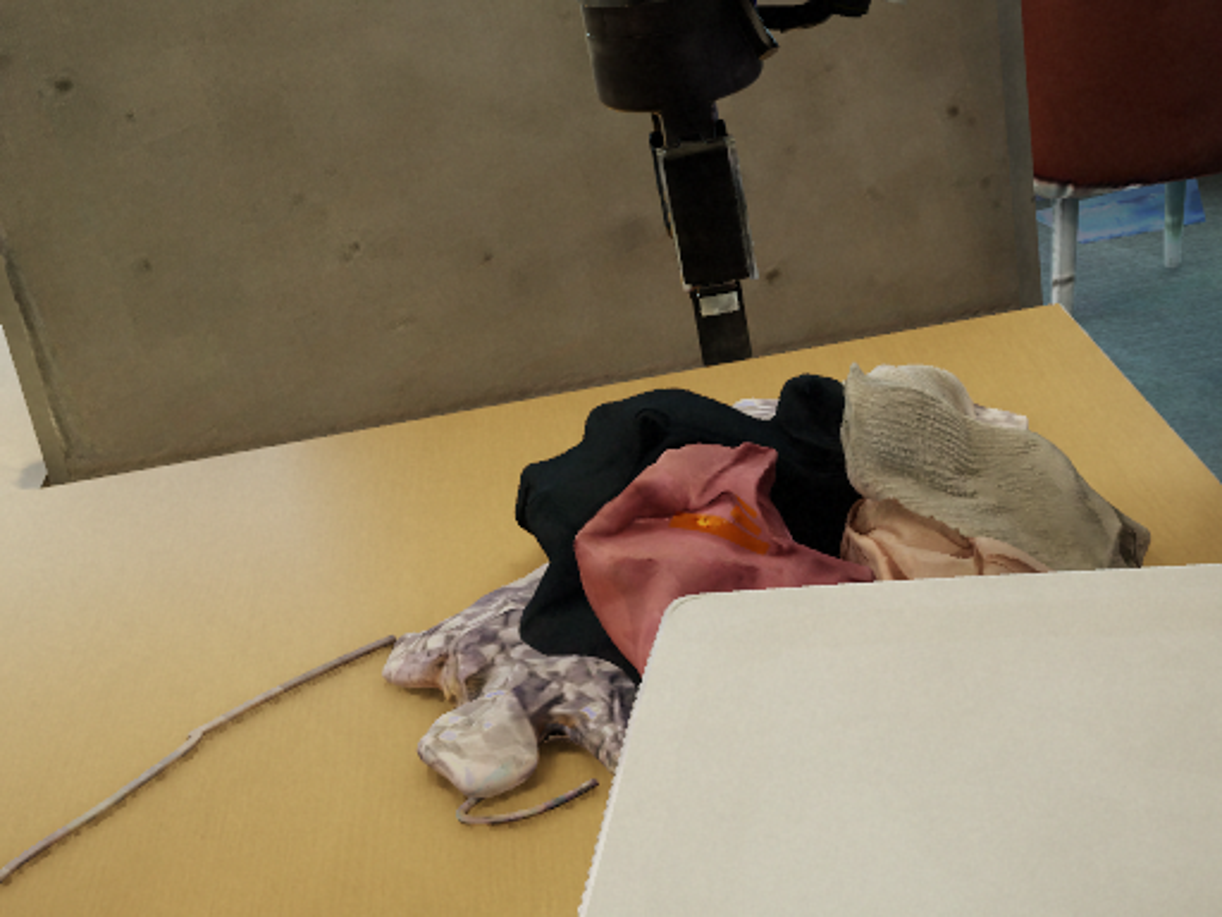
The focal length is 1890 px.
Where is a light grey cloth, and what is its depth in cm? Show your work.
Position in the image: (939, 440)
Edge pixels: (845, 411), (1143, 525)
Size in the image = √((1143 - 845)² + (525 - 411)²) = 319 px
Physical size ≈ 16.6 cm
Depth = focal length × physical size / size in the image = 1890 × 16.6 / 319 = 98.4 cm
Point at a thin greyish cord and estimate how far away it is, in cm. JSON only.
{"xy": [206, 729], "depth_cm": 104.0}
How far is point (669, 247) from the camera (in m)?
1.376
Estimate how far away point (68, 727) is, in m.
1.078
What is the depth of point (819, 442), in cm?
104.5
